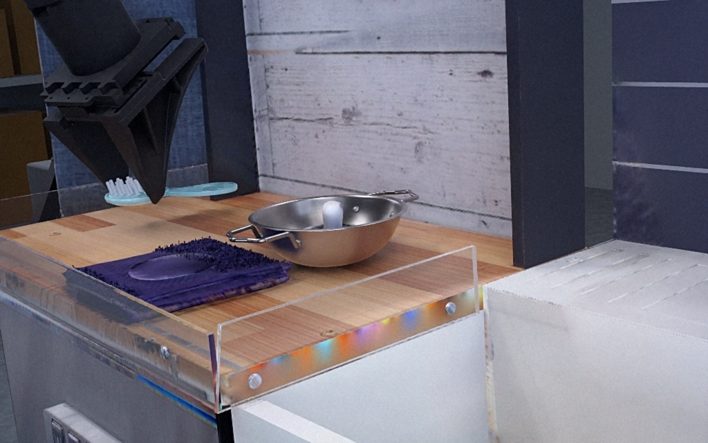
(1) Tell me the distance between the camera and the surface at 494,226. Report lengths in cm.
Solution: The depth is 60.3 cm.
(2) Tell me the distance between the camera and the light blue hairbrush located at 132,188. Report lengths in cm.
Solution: The depth is 69.0 cm.
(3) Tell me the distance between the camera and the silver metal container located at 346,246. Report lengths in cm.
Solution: The depth is 52.9 cm.
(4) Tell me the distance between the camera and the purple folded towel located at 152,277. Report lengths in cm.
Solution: The depth is 52.5 cm.
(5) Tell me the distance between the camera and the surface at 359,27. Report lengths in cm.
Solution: The depth is 66.6 cm.
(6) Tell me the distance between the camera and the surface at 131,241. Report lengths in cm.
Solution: The depth is 65.9 cm.
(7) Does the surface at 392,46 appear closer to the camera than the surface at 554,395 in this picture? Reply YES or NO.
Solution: NO
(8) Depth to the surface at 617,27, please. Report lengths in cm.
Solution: Roughly 54.4 cm from the viewpoint.
